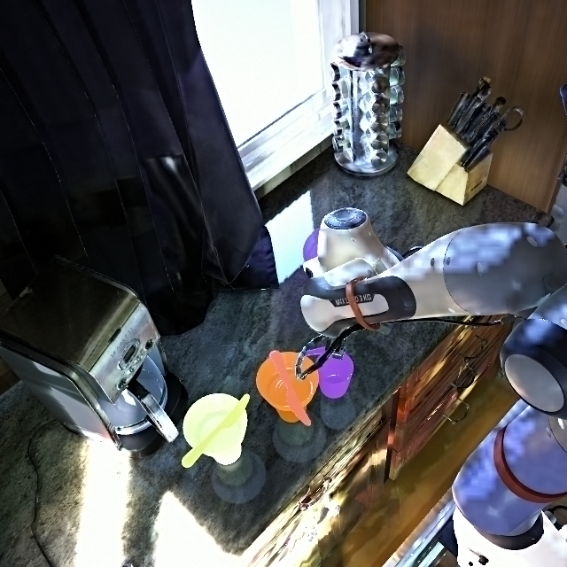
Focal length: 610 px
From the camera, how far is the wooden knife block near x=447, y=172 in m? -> 1.53 metres
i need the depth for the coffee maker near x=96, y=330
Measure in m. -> 1.01 metres
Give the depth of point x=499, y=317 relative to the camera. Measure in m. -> 1.77 metres
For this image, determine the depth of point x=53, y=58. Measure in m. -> 0.96 metres
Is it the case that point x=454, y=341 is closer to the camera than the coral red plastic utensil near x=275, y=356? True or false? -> false
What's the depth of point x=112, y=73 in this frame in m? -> 1.08 metres
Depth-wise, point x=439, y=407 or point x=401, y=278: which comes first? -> point x=401, y=278
